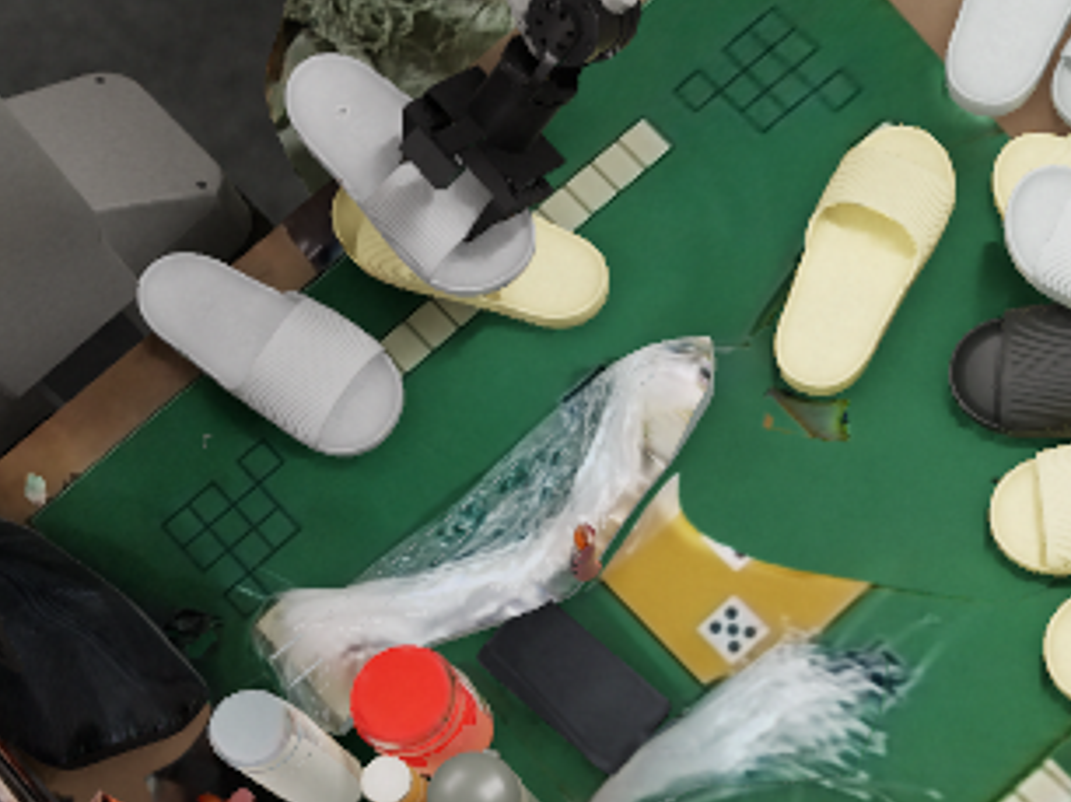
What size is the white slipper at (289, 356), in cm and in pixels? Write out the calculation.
Real span ≈ 26.7 cm
Endpoints: (150, 264), (394, 426)
Span in pixels = √((394 - 150)² + (426 - 264)²) = 293 px
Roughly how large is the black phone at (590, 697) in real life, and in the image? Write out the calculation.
Real span ≈ 15.6 cm
Endpoints: (504, 623), (643, 742)
Span in pixels = √((643 - 504)² + (742 - 623)²) = 183 px
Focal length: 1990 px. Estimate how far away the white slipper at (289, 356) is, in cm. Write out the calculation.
Depth = focal length · real span / span in pixels = 1990 · 26.7 / 293 = 181.3 cm
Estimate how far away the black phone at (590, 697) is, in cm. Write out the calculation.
Depth = focal length · real span / span in pixels = 1990 · 15.6 / 183 = 169.6 cm
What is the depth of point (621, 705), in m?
1.640
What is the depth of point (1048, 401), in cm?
163.4
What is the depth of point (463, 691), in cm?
154.7
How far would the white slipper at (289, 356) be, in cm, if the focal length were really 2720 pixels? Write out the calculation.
Depth = focal length · real span / span in pixels = 2720 · 26.7 / 293 = 247.9 cm
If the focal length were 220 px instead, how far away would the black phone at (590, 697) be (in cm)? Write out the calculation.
Depth = focal length · real span / span in pixels = 220 · 15.6 / 183 = 18.8 cm
